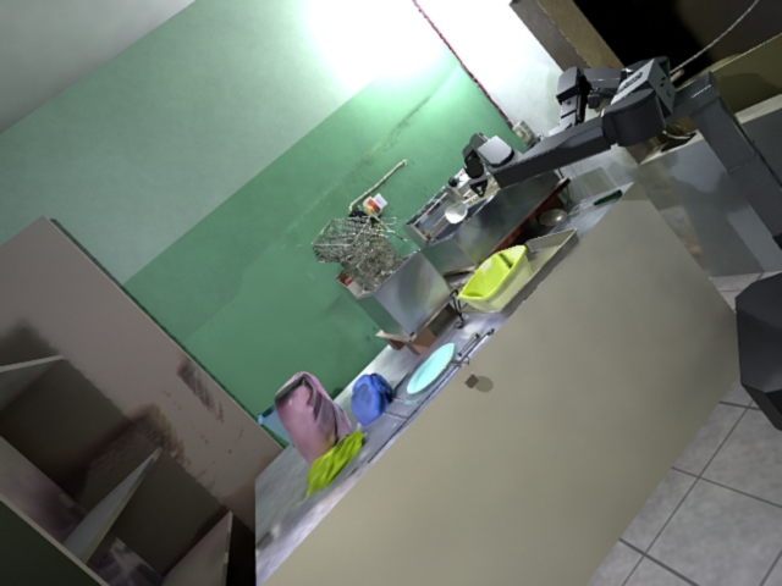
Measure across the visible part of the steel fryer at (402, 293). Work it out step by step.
Actual span ≈ 21.5 cm
Endpoints: (389, 278), (425, 318)
Span in the image = √((425 - 389)² + (318 - 278)²) = 54 px
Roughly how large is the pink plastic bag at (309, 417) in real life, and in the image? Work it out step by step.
Actual span ≈ 29.7 cm
Endpoints: (283, 385), (333, 446)
Span in the image = √((333 - 283)² + (446 - 385)²) = 79 px
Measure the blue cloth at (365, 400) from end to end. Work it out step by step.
Actual span ≈ 17.4 cm
Endpoints: (353, 413), (386, 380)
Span in the image = √((386 - 353)² + (413 - 380)²) = 47 px
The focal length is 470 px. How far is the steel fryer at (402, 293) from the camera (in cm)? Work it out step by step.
Depth = focal length · actual span / span in the image = 470 · 21.5 / 54 = 187.1 cm
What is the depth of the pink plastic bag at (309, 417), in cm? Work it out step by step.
Depth = focal length · actual span / span in the image = 470 · 29.7 / 79 = 176.7 cm
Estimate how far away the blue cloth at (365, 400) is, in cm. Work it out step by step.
Depth = focal length · actual span / span in the image = 470 · 17.4 / 47 = 174.0 cm
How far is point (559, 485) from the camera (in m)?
1.614
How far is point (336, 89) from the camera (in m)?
2.487
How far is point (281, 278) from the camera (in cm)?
237.2
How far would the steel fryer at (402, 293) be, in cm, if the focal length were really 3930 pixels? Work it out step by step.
Depth = focal length · actual span / span in the image = 3930 · 21.5 / 54 = 1564.7 cm
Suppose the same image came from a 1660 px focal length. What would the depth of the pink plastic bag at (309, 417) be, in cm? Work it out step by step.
Depth = focal length · actual span / span in the image = 1660 · 29.7 / 79 = 624.1 cm
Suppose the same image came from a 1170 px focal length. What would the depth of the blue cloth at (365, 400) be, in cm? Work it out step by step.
Depth = focal length · actual span / span in the image = 1170 · 17.4 / 47 = 433.1 cm
